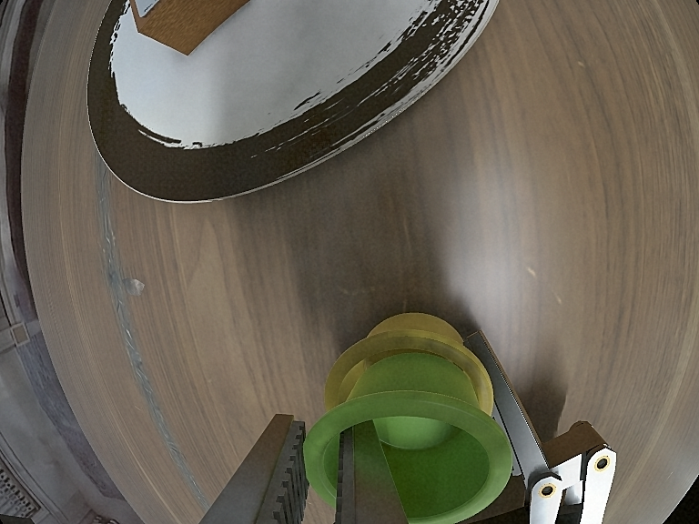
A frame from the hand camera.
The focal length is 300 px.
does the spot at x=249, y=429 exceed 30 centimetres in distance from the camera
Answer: no
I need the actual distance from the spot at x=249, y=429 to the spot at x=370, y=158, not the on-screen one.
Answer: approx 16.2 centimetres
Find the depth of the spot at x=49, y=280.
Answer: Somewhere near 20.7 centimetres.
